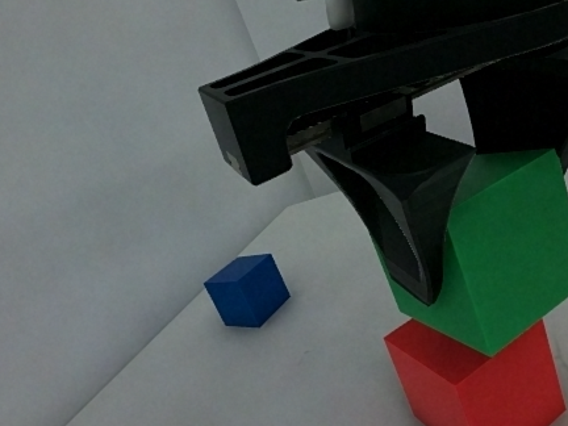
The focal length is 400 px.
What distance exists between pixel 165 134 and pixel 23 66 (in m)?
0.172

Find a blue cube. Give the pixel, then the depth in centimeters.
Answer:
(259, 276), 37.4 centimeters

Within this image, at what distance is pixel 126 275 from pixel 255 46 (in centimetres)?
58.4

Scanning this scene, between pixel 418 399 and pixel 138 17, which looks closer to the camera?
pixel 418 399

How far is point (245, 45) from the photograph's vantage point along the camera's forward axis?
0.806 metres

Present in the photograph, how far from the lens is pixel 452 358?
6.30 inches

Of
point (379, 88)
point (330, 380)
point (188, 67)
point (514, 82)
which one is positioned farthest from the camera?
point (188, 67)

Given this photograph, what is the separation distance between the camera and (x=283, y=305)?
38.8cm

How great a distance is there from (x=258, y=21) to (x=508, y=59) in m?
0.780

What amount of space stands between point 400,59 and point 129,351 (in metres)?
0.418

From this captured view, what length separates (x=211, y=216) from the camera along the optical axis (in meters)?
0.582

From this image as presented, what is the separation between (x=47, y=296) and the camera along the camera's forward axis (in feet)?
1.197

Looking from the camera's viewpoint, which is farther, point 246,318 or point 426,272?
point 246,318

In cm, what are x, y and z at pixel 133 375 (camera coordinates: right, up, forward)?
(-13.9, -15.2, 38.3)

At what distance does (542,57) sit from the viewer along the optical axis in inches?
4.61

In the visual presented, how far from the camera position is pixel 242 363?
322mm

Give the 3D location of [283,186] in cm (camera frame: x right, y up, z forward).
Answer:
(0.1, 5.3, 79.5)

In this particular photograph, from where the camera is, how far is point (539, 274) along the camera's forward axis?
12.5 cm
